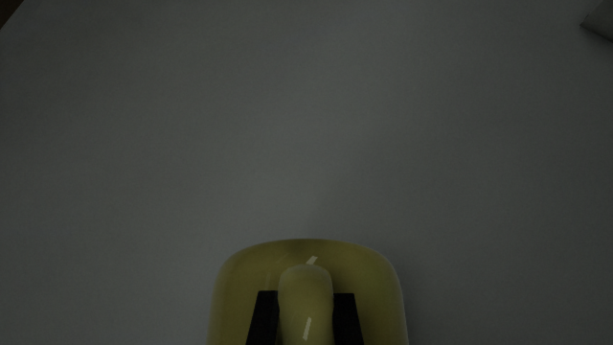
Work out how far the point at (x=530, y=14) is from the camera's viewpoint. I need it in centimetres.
approx. 32.1 cm
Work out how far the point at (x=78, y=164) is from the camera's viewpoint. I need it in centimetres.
approx. 28.8 cm
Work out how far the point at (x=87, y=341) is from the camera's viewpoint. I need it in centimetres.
approx. 23.8 cm
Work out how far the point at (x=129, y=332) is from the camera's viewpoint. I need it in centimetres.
approx. 23.9 cm
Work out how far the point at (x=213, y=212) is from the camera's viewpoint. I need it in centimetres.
approx. 26.7 cm
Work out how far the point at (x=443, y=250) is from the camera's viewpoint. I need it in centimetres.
approx. 24.9 cm
